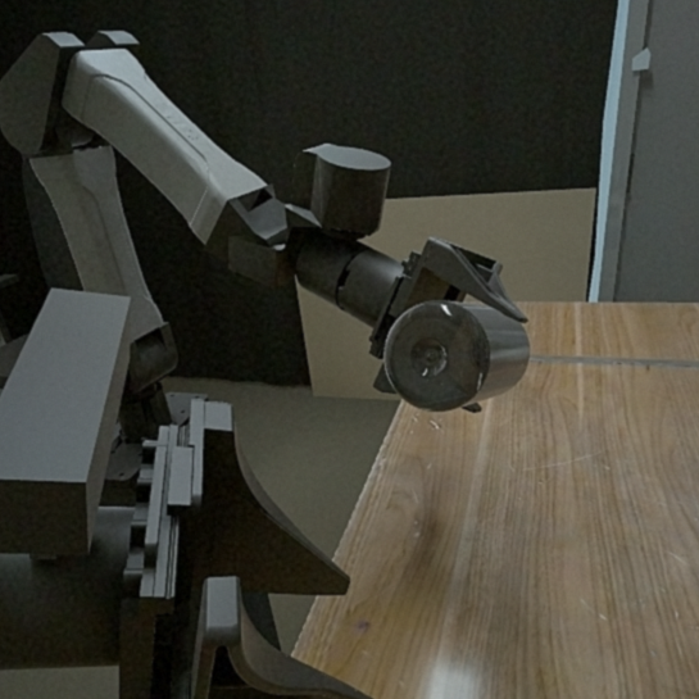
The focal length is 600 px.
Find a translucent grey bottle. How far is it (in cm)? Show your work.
Pixel: (459, 357)
Opposite edges: (456, 301), (456, 410)
Span in the image = 410 - 301 = 109 px
Real span ≈ 6.0 cm
Depth = focal length · real span / span in the image = 600 · 6.0 / 109 = 33.0 cm
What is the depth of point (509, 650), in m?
0.440
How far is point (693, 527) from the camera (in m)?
0.527
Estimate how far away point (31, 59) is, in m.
0.504
